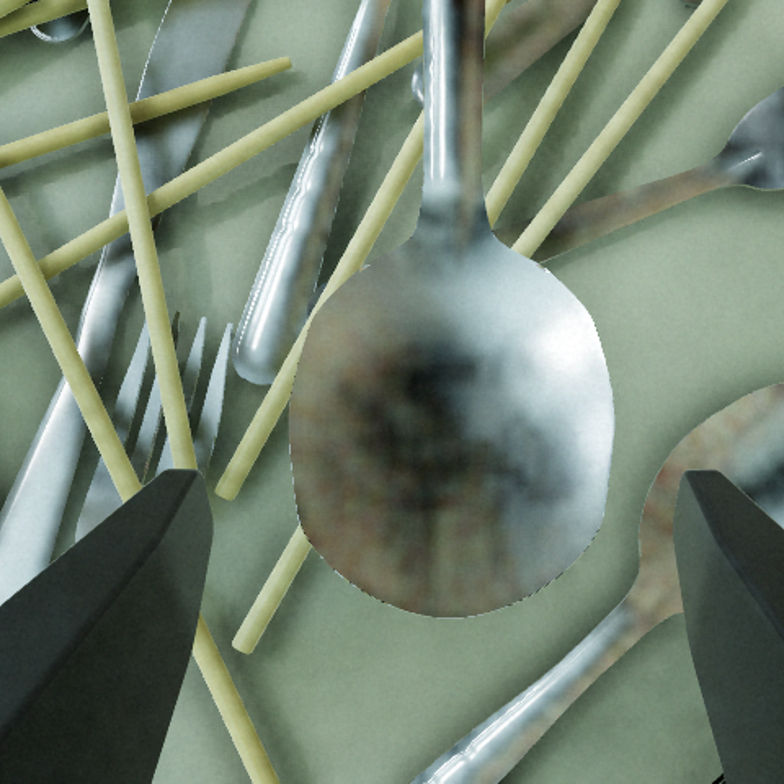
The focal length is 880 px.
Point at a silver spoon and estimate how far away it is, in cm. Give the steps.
Pixel: (495, 438)
Edge pixels: (318, 309), (585, 309)
Size in the image = 585 − 318 = 267 px
Actual size ≈ 3.7 cm
Distance = focal length × actual size / size in the image = 880 × 3.7 / 267 = 12.2 cm
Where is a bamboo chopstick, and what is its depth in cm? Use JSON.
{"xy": [0, 219], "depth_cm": 20.4}
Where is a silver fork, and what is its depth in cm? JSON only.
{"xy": [770, 154], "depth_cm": 21.1}
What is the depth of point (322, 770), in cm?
19.2
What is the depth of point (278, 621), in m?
0.198
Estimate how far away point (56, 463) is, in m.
0.202
